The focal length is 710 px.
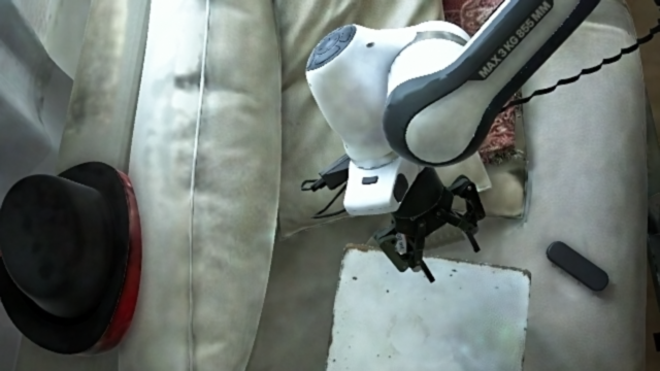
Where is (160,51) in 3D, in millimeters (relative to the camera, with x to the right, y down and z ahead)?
(-239, -190, 1006)

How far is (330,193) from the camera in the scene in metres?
1.178

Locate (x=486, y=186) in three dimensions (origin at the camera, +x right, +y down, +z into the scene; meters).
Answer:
(0.265, 0.001, 1.209)

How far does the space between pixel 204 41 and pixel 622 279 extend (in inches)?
31.54

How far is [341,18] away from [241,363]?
548 mm

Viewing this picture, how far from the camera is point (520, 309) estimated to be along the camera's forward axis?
987 mm

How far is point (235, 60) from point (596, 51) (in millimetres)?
680

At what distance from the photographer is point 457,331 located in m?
0.988

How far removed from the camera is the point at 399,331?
0.995m

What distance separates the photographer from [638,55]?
4.410 ft

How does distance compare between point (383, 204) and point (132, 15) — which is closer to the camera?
point (383, 204)

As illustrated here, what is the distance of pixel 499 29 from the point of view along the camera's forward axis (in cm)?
62.0

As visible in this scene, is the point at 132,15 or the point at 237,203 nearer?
the point at 237,203

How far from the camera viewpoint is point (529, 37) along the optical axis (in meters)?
0.622

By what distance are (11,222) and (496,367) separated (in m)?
0.653

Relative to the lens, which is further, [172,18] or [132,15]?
[132,15]

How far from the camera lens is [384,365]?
98.6cm
